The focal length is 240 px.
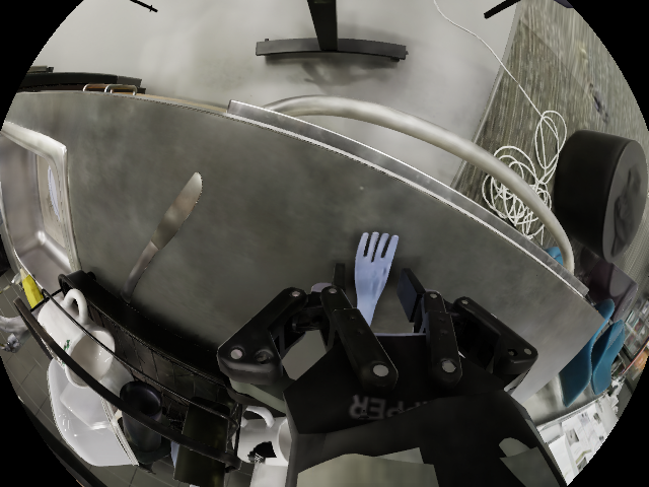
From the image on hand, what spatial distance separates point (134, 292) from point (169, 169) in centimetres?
16.7

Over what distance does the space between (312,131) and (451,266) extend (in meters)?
0.154

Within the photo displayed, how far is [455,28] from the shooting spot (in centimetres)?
62.1

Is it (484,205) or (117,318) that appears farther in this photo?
(484,205)

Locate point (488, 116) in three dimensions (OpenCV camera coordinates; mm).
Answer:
(753, -585, 793)

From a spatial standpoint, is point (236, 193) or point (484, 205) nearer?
point (236, 193)

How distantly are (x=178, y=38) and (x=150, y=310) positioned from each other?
1.282 metres

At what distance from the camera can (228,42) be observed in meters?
0.718

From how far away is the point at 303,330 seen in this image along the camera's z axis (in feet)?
0.386

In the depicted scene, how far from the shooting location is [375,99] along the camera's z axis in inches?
32.61

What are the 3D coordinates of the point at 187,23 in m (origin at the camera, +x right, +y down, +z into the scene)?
(-0.668, -1.068, 0.648)

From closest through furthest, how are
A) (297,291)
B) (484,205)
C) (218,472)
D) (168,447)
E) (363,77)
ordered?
1. (297,291)
2. (218,472)
3. (168,447)
4. (363,77)
5. (484,205)

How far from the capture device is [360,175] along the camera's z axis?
144mm

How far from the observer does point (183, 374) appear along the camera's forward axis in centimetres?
25.6

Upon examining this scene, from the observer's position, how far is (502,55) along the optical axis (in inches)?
24.94

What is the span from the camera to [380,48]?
0.669m

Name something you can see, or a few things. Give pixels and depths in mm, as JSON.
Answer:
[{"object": "table knife", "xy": [156, 240], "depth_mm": 174}, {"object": "black dish rack", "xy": [219, 457], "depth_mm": 118}, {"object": "pouf", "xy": [580, 189], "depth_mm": 669}, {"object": "blue plastic fork", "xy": [366, 280], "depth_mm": 175}]

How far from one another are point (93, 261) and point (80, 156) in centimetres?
13.3
